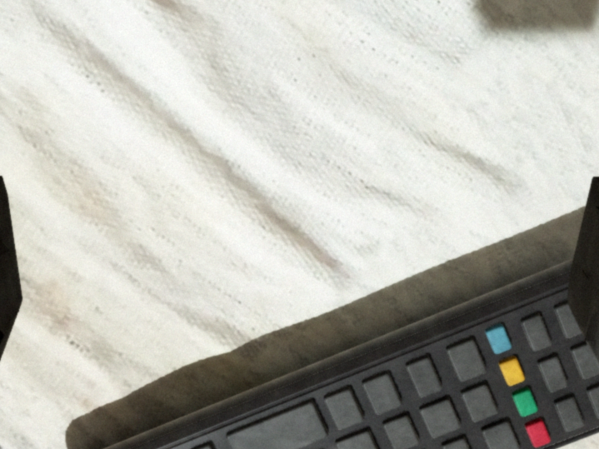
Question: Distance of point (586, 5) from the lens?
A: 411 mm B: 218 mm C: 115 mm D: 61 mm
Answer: B

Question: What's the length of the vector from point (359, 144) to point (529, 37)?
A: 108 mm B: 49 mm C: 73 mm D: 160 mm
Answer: B

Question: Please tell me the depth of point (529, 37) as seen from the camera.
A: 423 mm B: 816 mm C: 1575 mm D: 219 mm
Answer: D

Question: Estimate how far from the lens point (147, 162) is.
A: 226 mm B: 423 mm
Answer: A

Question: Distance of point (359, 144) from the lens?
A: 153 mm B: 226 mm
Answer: B

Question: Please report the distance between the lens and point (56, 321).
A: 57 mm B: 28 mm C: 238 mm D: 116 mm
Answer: C

